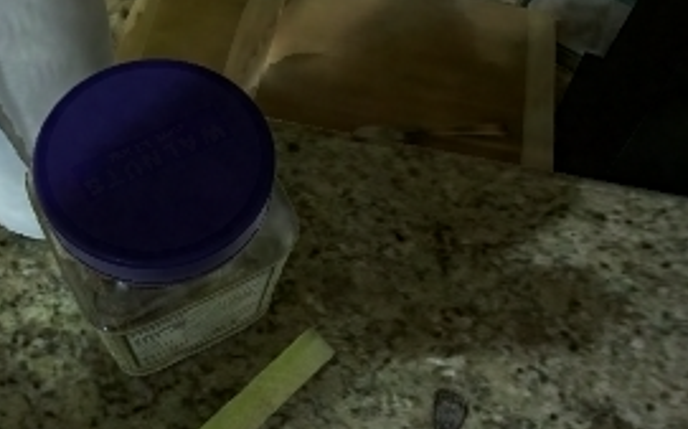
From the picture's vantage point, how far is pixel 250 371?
1.183 feet

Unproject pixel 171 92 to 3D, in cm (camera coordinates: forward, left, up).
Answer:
(24.7, 8.7, 5.9)

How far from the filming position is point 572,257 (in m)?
0.478

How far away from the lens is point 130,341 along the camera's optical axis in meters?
0.251

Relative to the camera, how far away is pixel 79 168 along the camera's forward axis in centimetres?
21.5

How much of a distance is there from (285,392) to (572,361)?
0.234m

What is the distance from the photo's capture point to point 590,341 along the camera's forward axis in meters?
0.446

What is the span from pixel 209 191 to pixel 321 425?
8.29 inches

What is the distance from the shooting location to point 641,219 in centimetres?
51.1

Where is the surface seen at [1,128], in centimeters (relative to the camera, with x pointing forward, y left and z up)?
(25.6, 19.3, 5.1)

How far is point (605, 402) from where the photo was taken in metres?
0.425

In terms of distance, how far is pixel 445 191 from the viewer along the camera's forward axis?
47.9cm
